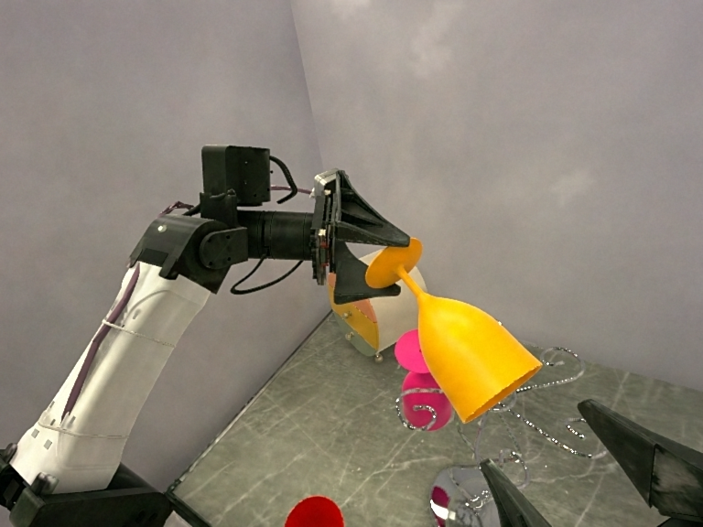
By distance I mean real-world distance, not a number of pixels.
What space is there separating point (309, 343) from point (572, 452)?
0.746 metres

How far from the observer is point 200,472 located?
0.720 m

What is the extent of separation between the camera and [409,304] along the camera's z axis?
846 mm

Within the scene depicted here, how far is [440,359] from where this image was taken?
0.972 feet

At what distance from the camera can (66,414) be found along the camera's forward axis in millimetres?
265

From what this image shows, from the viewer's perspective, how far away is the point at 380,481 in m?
0.670

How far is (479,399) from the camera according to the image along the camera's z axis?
0.268 m

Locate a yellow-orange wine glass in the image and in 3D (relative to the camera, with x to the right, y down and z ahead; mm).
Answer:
[467, 340], at (96, 64, 287)

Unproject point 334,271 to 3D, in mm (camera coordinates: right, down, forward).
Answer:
(-22, 10, 455)

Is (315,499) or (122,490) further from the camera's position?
(315,499)

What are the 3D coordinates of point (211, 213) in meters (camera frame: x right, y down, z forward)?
(-0.149, -0.053, 0.370)

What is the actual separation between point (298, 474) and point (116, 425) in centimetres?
51.2

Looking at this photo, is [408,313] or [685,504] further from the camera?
[408,313]

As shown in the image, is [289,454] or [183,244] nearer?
[183,244]

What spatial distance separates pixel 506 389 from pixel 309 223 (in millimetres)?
261

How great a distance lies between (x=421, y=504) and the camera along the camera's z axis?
630mm

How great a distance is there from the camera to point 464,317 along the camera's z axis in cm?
30.2

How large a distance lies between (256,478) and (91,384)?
54.3cm
